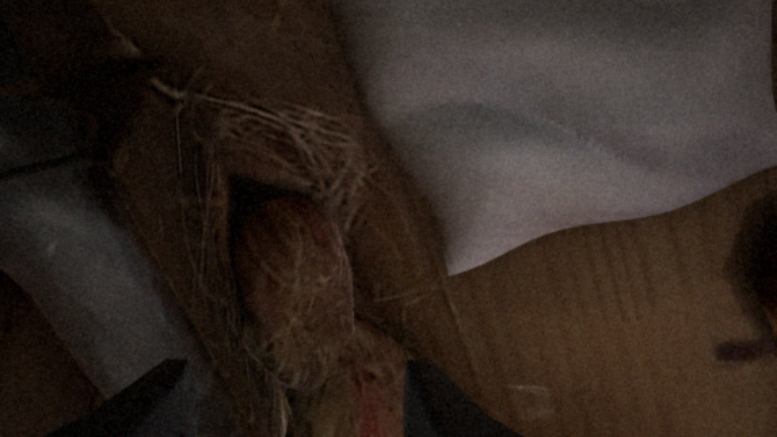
1. Fingertips to the small cardboard box located at <156, 190>, what's the distance, in cm? A rough figure will do.
13 cm
2. Which horizontal and vertical shift centers the end effector on the surface at <587, 103>, in cm? A rough figure will do.
right by 9 cm and up by 0 cm
3. What distance lies between the surface at <69, 318> and the tips of the gripper, in cm? A rough figure will do.
18 cm
4. What left-right and up-down translation of the end effector aligns it with the surface at <212, 411>, leaving depth alone, in cm? A rough figure will do.
left by 4 cm and down by 10 cm
